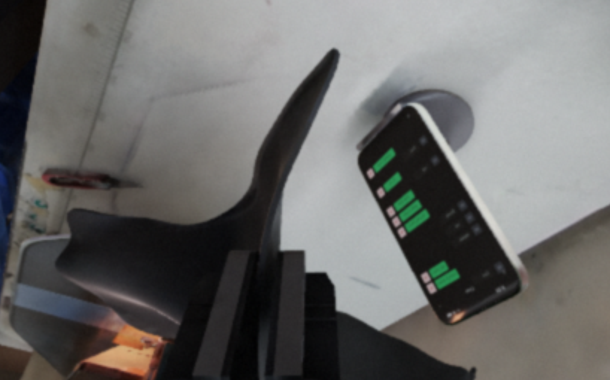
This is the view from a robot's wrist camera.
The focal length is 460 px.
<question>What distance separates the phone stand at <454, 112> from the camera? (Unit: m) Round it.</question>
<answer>0.39 meters</answer>
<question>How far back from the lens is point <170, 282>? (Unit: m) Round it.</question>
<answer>0.18 meters</answer>
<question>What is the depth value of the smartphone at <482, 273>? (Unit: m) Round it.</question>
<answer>0.31 meters</answer>
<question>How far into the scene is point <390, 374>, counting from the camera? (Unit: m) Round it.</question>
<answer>0.22 meters</answer>
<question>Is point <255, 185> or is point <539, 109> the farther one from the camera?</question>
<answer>point <539, 109></answer>
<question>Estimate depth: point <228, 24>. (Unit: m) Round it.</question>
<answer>0.35 meters</answer>
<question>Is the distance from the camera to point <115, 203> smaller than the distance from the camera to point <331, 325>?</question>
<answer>no</answer>
